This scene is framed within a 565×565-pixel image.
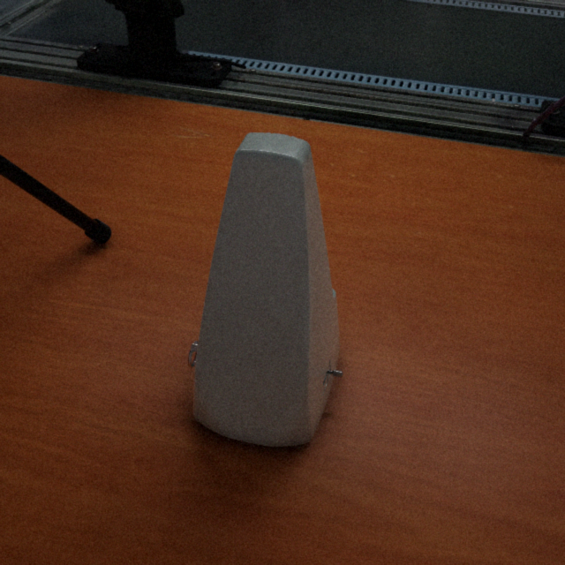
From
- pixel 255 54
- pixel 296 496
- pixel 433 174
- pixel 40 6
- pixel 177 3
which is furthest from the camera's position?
pixel 40 6

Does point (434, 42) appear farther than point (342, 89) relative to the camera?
Yes

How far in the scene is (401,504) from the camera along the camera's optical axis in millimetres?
444

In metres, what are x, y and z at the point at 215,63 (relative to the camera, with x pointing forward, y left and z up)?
(0.934, 0.088, 0.290)

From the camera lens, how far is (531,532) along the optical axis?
1.415 ft

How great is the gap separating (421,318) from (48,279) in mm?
317

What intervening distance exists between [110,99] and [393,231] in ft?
1.389

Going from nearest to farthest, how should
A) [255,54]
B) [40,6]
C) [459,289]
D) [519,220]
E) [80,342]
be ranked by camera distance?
[80,342]
[459,289]
[519,220]
[255,54]
[40,6]

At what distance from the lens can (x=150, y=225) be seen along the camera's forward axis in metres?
0.673

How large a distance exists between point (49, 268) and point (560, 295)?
444mm

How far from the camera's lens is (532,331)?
22.58 inches

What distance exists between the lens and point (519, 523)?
1.431 feet

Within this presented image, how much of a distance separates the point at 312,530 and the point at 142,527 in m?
0.103

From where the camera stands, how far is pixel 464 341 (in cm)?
56.2

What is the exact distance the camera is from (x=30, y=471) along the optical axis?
45.4 cm

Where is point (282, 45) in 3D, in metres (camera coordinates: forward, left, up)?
(1.059, 0.001, 0.355)

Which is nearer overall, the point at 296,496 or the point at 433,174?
the point at 296,496

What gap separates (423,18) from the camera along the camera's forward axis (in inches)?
46.12

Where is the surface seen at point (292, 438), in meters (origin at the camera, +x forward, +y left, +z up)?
(0.469, -0.007, -0.103)

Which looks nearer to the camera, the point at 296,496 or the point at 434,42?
the point at 296,496

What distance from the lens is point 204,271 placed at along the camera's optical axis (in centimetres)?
62.1

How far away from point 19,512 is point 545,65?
0.928 m

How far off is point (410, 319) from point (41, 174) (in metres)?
0.416
